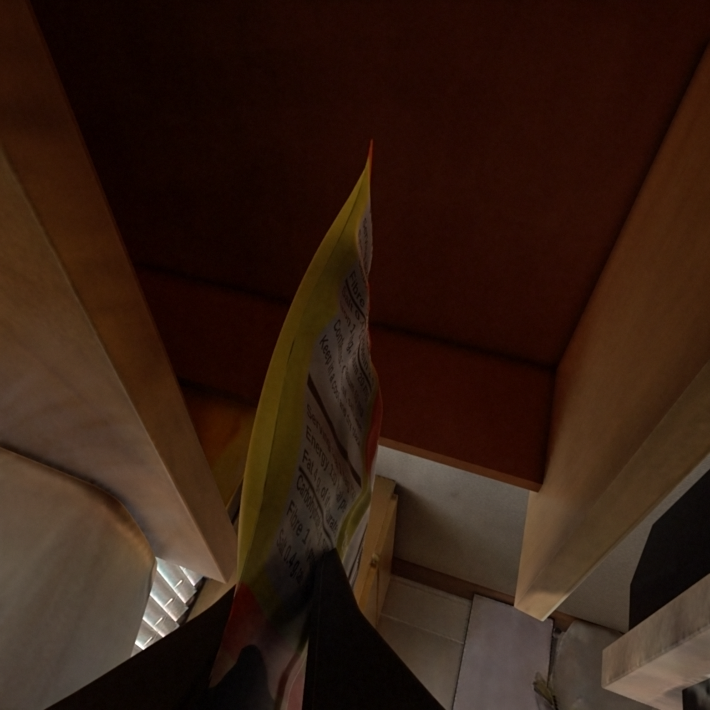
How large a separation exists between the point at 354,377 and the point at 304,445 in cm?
4.5

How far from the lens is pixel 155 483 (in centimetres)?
24.7

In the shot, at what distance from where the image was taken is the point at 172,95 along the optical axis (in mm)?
347

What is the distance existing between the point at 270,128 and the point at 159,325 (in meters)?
0.19

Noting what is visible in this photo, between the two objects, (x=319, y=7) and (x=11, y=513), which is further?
(x=319, y=7)

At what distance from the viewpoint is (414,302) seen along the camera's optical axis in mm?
408

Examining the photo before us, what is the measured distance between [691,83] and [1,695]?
15.69 inches

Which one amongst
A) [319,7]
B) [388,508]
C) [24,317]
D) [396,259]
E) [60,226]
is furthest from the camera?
[388,508]

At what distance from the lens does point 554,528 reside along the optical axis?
28.2cm

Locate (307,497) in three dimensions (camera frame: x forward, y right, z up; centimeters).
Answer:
(8.3, -0.7, -2.3)

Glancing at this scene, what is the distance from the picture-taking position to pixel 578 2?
241 mm

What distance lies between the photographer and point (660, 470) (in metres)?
0.19

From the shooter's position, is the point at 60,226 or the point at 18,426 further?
the point at 18,426

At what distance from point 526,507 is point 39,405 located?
156.7cm

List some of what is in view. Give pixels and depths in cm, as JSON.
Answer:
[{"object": "snack packet", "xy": [326, 406], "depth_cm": 10.2}, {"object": "chest lowest drawer", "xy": [385, 557], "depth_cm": 177.8}]

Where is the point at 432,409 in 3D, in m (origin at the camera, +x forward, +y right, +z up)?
(0.383, 0.057, -0.040)

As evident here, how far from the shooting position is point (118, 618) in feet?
0.93

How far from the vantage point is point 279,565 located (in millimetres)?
76
